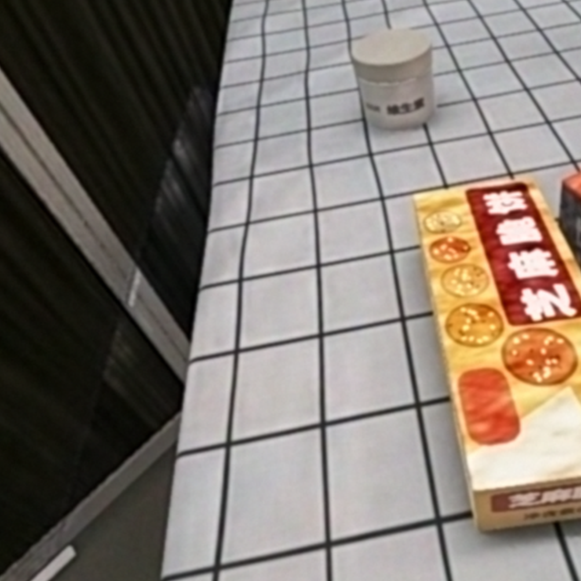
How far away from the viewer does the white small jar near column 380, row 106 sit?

35.6 cm

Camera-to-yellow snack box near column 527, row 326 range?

18.4 cm

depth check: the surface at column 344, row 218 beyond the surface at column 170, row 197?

No

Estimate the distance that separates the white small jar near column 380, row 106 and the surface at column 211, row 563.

27.9 cm

